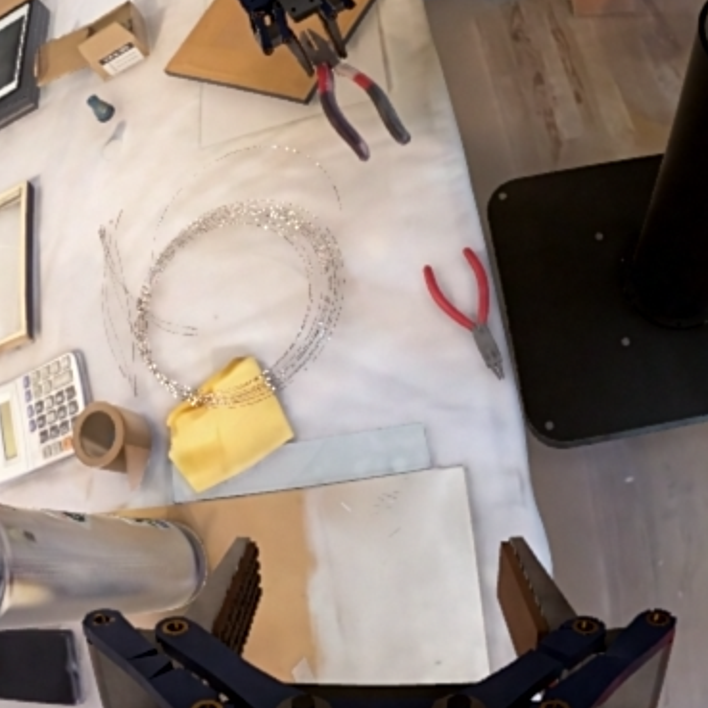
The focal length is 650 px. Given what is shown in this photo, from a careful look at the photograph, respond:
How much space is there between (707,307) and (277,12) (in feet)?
2.74

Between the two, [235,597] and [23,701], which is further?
[23,701]

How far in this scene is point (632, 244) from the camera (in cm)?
103.3

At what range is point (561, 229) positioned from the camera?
3.567 feet

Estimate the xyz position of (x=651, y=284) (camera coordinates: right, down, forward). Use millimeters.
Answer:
(459, -107, 931)

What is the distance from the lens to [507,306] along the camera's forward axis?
1079mm

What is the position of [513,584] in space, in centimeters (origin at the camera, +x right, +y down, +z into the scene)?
(4.4, 6.5, 17.1)

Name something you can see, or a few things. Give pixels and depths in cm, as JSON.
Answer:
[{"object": "red handled wire cutters", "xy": [488, 342], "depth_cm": 53.5}, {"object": "pale flat strip", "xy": [334, 465], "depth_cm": 54.7}, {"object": "white calculator", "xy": [20, 421], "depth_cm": 64.4}]

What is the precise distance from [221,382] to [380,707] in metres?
0.49

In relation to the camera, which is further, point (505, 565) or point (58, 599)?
point (58, 599)

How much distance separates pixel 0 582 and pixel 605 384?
36.10 inches

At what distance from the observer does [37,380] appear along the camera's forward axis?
649 millimetres

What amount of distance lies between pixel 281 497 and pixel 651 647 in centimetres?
45.0

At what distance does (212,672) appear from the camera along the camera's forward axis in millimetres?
120

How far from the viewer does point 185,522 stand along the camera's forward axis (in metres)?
0.57

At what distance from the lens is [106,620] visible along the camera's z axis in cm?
13.9

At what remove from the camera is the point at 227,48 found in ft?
2.32

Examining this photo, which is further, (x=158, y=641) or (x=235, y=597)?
(x=235, y=597)
